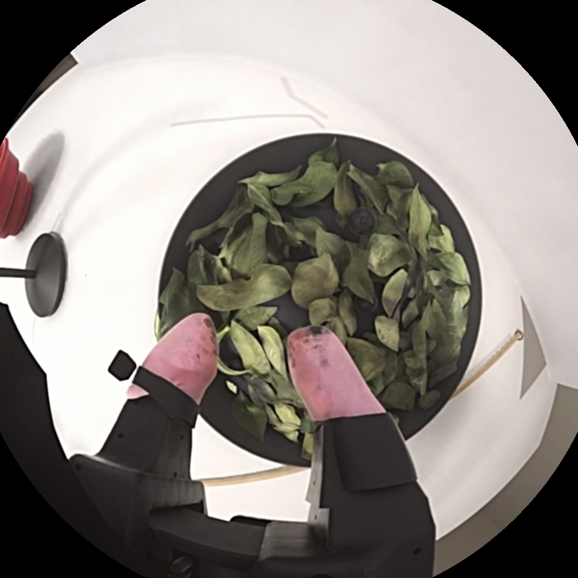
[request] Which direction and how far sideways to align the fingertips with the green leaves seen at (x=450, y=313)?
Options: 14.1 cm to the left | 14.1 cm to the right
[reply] 14.1 cm to the right
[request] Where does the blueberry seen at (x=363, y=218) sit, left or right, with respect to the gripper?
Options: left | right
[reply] right
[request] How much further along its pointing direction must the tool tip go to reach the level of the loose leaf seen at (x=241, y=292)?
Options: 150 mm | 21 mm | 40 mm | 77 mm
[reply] 40 mm
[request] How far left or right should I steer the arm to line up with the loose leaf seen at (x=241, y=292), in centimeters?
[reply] 1.6 cm to the left.
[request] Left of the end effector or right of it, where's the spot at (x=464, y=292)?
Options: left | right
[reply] right
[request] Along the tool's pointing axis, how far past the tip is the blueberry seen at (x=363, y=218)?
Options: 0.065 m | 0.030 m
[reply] 0.065 m
